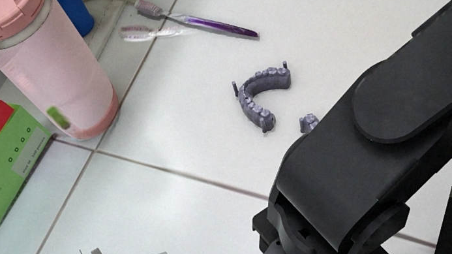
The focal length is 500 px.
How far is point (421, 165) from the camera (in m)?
0.28
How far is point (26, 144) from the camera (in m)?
0.63
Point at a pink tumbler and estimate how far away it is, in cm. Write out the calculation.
Location: (53, 61)
Edges: (24, 94), (88, 47)
Apparent size = √((88 − 24)² + (94 − 47)²) = 79 px
Real size ≈ 8.8 cm
Depth = focal length × real size ÷ apparent size = 500 × 8.8 ÷ 79 = 55.7 cm
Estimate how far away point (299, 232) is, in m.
0.34
